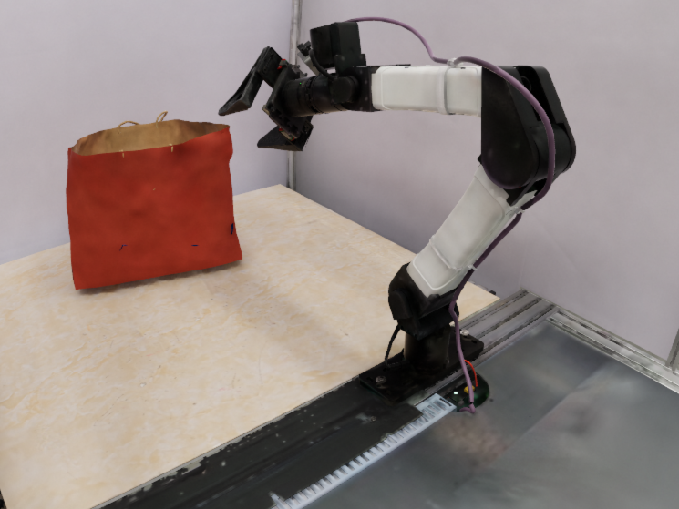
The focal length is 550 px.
[request] Which is closer: the point at (227,286), the red paper bag at (117,193)?
[reply] It's the red paper bag at (117,193).
[request] What's the camera's distance to the point at (39,497)?
[reply] 54.4 cm, roughly.
[request] Looking at this photo, what's the depth of the point at (266,406)?
[reply] Looks like 70.5 cm.
[request] Checking: how far is the red paper bag at (117,193) from the point at (227,286)?
[reply] Approximately 25.8 cm.
[request] Give the depth of the point at (644,290) relative to the camera.
[reply] 78.3 cm.
